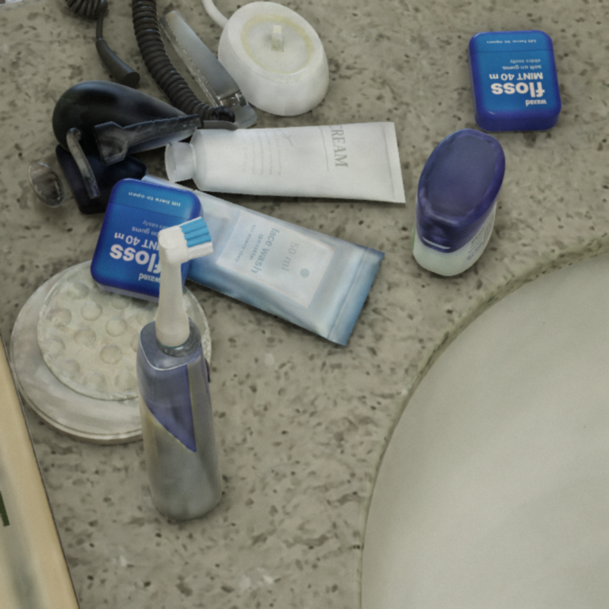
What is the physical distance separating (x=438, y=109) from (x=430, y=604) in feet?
0.81

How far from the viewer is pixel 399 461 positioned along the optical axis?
911 millimetres

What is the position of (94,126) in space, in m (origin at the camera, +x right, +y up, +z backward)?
(-0.097, 0.083, -0.850)

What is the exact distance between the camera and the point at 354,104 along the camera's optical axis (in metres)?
0.91

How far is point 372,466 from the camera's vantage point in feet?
2.68

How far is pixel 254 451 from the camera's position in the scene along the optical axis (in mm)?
821

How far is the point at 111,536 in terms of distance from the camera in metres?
0.80

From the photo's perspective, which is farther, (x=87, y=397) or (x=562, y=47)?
(x=562, y=47)

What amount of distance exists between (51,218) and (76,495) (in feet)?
0.47

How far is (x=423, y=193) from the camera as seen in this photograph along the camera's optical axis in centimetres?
81.9

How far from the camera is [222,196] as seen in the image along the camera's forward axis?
883mm

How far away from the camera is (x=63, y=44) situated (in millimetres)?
924

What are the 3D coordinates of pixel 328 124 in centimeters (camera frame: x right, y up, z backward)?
(1.2, 8.9, -90.3)

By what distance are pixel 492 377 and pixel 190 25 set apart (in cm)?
23.5

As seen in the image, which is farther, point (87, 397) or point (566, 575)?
point (566, 575)

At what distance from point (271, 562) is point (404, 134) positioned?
0.758ft

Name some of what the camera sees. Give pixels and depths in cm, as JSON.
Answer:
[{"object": "toiletry bottle", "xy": [477, 161], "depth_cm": 82.8}, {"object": "black corded appliance", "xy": [94, 123], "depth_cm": 85.7}, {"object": "nail clipper", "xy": [195, 60], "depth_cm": 90.7}, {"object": "white tube", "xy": [243, 160], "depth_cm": 85.9}, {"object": "electric toothbrush", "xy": [174, 384], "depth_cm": 68.4}]
